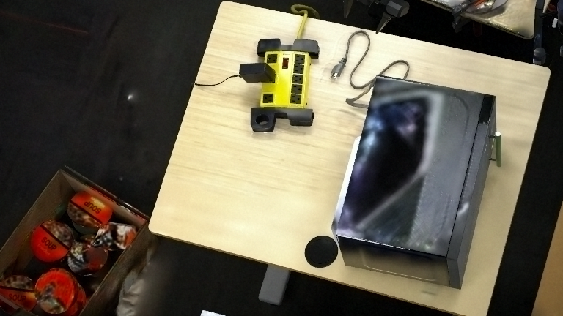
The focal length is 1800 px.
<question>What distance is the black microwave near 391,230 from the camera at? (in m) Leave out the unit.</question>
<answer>4.29</answer>
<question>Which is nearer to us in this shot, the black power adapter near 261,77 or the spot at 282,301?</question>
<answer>black power adapter near 261,77</answer>
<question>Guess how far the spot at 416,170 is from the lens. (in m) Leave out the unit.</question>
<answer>4.34</answer>
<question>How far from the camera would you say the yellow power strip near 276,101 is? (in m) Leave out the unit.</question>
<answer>4.69</answer>
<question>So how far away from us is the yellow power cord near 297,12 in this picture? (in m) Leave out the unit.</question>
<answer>4.84</answer>
